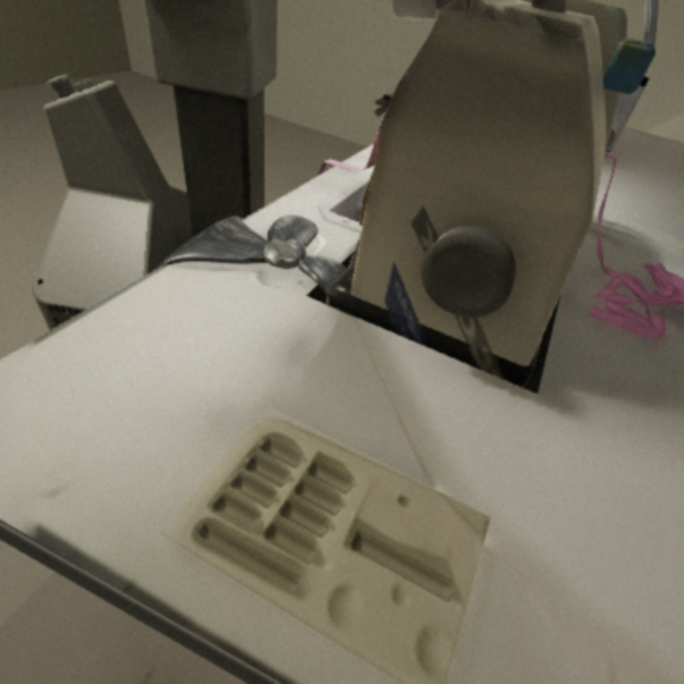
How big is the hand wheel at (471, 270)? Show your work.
Real span ≈ 6.2 cm
Edge pixels: (437, 305), (503, 239)
Span in pixels = √((503 - 437)² + (305 - 239)²) = 93 px
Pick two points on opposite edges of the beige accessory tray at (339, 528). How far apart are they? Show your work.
Real span ≈ 15.1 cm
Edge pixels: (219, 460), (465, 613)
Span in pixels = √((465 - 219)² + (613 - 460)²) = 290 px
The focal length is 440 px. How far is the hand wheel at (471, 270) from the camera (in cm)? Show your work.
Depth = focal length × real span / span in pixels = 440 × 6.2 / 93 = 29.3 cm
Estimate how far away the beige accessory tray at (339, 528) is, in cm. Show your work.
Depth = focal length × real span / span in pixels = 440 × 15.1 / 290 = 22.9 cm
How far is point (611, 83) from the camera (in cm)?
35.6
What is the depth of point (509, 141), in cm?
27.8
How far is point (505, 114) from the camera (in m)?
0.277
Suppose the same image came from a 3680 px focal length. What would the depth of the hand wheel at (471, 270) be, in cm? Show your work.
Depth = focal length × real span / span in pixels = 3680 × 6.2 / 93 = 245.3 cm
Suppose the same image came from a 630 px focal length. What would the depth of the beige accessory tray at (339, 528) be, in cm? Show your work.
Depth = focal length × real span / span in pixels = 630 × 15.1 / 290 = 32.8 cm
